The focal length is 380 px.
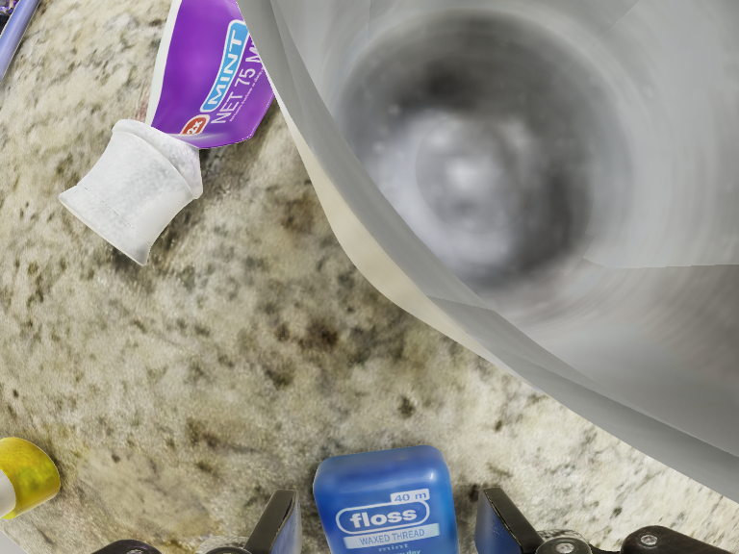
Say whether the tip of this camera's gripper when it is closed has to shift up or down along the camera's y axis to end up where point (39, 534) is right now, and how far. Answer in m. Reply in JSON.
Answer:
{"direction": "down", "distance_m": 0.058}

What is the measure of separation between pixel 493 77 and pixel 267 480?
0.14 m

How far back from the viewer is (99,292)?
0.356ft

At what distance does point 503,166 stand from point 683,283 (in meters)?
0.06

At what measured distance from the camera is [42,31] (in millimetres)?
105

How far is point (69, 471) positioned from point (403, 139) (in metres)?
0.18

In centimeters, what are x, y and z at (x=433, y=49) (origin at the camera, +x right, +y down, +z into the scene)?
(1.8, -6.4, 9.3)

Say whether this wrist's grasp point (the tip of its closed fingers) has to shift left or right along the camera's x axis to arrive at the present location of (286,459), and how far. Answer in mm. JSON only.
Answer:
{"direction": "left", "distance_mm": 32}

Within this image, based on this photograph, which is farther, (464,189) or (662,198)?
(464,189)

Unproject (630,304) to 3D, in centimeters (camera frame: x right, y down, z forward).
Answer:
(5.3, 0.6, 6.5)

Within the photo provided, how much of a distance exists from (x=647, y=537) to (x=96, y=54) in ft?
0.74

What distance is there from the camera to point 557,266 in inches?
3.84

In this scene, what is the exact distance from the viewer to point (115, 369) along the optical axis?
109mm

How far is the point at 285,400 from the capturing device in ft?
0.36

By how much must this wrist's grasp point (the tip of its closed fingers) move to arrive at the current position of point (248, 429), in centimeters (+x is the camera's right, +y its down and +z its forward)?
(-4.4, -2.6, 0.6)

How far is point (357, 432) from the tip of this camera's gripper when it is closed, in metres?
0.03

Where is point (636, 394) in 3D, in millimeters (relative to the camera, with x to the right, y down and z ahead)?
(24, 11, 27)

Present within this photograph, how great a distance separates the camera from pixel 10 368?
10.9cm

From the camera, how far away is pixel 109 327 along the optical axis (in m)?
0.11

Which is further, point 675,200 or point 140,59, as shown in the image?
point 140,59

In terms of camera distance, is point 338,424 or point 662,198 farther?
point 338,424

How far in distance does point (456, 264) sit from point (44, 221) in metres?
0.15

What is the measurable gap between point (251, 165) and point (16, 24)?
0.16 metres

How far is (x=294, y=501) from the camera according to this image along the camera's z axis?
0.09m

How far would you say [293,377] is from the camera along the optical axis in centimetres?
10.9
